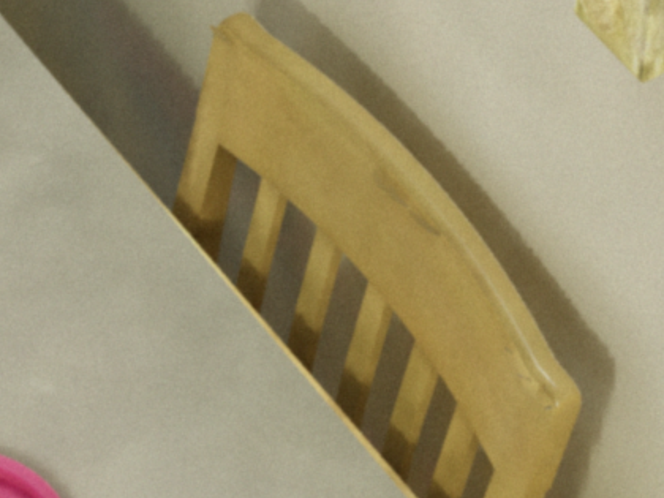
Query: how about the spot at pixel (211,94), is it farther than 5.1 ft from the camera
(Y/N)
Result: Y
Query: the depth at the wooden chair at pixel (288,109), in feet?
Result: roughly 8.0 ft
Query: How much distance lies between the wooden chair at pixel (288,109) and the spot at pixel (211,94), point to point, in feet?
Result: roughly 0.3 ft
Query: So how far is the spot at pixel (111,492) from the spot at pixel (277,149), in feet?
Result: roughly 0.9 ft
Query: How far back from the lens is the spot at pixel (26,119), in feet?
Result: roughly 8.5 ft
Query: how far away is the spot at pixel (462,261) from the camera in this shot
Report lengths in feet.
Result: roughly 7.7 ft
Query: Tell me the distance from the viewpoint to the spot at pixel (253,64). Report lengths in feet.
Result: roughly 8.1 ft
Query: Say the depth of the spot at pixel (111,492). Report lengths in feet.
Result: roughly 7.8 ft
